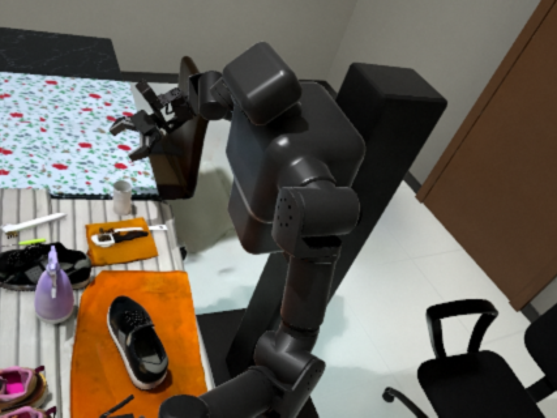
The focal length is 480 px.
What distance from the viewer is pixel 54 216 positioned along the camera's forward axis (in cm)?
130.0

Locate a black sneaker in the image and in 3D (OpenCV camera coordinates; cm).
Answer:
(141, 337), at (-31.9, 29.9, 110.1)

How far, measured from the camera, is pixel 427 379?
1.72 m

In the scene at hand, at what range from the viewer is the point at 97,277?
1214mm

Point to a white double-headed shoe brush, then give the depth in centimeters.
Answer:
(18, 227), 123.9 centimeters

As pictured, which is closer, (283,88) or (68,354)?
(283,88)

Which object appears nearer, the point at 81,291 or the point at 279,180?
the point at 279,180

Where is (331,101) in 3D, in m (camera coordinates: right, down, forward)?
(0.113, -0.227, 1.017)

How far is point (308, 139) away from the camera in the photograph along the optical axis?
895mm

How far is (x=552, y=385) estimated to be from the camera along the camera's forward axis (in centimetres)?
181.1

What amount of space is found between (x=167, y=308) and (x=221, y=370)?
61.3 centimetres

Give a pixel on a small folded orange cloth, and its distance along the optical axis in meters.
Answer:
(146, 248), 1.324 meters

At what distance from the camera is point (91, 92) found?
5.965 ft

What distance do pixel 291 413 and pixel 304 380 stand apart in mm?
61

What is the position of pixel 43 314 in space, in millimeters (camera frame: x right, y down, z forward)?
(-530, 237, 1061)

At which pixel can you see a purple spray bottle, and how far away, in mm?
[58, 311], 1063 mm

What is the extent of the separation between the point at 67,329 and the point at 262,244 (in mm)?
495

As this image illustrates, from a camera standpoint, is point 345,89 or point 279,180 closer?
point 279,180

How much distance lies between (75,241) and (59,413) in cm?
47.6

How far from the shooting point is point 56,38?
2048 millimetres

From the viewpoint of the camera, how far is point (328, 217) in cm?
81.4
